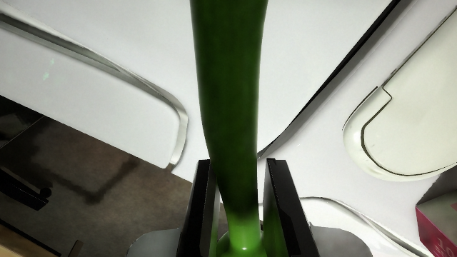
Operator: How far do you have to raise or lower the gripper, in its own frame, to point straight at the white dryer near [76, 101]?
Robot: down 4.2 centimetres
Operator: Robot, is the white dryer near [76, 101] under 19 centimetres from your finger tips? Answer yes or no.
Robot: no
